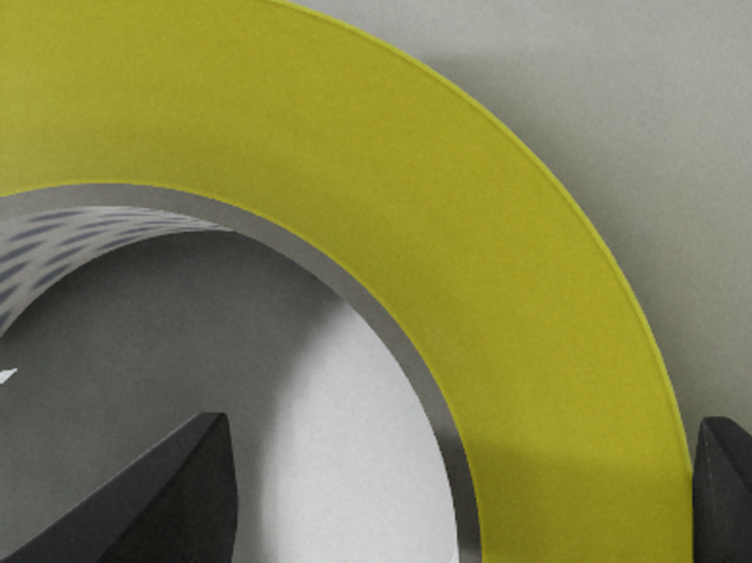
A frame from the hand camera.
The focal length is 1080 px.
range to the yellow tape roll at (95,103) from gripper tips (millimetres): 55
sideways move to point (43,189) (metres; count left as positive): +0.045
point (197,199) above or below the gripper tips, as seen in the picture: above
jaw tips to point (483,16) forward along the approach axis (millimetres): 73
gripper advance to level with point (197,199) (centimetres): 1.5
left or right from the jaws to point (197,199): left
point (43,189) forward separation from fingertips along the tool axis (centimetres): 1.6
